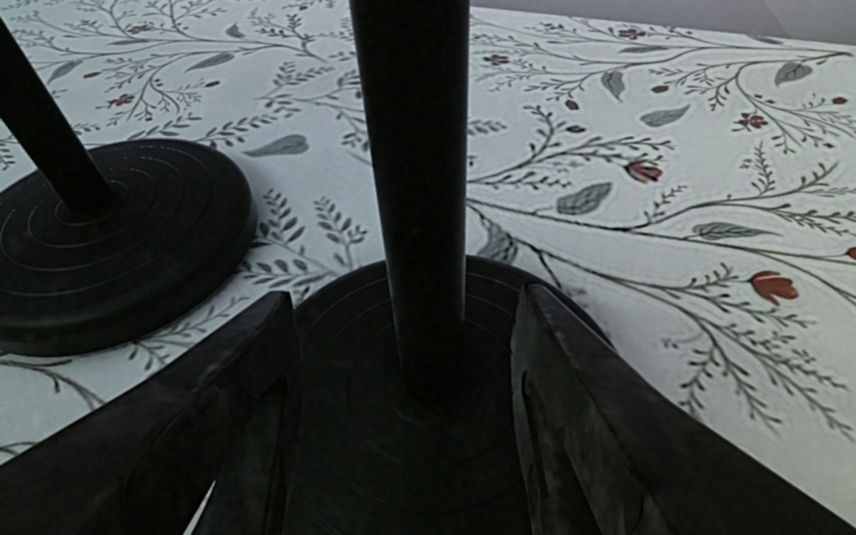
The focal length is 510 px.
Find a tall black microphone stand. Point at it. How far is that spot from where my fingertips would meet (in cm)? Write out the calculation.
Where the fingertips would meet: pixel (410, 325), depth ≈ 8.9 cm
Tall black microphone stand: pixel (170, 207), depth ≈ 19.4 cm
Ahead = object depth - fingertip depth = 19.4 - 8.9 = 10.5 cm
Right of the fingertips ≈ -9.6 cm
Down from the fingertips ≈ -3.3 cm
Total distance = √(ahead² + right² + down²) = √(10.5² + (-9.6)² + (-3.3)²) = 14.6 cm
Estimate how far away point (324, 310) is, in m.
0.159
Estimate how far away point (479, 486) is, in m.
0.119
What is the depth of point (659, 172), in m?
0.228
